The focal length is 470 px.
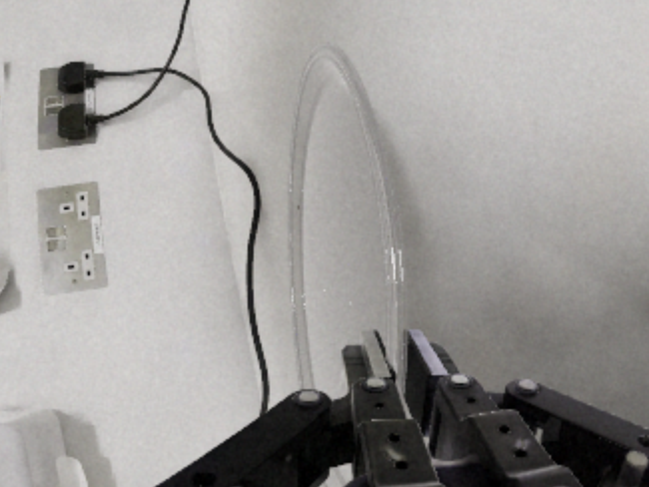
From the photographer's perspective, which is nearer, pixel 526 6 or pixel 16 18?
pixel 526 6

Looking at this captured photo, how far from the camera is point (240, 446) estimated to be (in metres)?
0.094

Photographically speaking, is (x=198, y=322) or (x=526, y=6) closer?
(x=526, y=6)

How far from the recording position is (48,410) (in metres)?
0.465

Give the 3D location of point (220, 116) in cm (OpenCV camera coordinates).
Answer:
(-13.3, -16.5, 58.5)

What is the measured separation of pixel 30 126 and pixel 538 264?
652 mm

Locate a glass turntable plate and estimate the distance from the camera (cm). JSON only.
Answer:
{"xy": [334, 200], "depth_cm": 24.3}

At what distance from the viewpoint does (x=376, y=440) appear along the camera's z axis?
0.293ft

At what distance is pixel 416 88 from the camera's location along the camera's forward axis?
0.212m

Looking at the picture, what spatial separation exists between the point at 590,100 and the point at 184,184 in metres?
0.558

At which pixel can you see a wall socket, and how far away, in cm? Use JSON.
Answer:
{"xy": [82, 232], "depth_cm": 54.4}

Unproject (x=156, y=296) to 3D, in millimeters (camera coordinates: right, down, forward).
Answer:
(-208, 65, 558)

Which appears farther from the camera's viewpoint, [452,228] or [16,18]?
[16,18]

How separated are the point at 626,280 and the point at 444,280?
0.096 meters

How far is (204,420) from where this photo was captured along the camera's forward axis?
1.749 ft

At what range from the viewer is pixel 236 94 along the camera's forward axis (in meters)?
0.502

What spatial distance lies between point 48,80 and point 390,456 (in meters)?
0.709

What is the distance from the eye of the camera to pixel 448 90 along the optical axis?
192 millimetres

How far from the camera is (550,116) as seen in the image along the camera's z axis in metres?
0.145
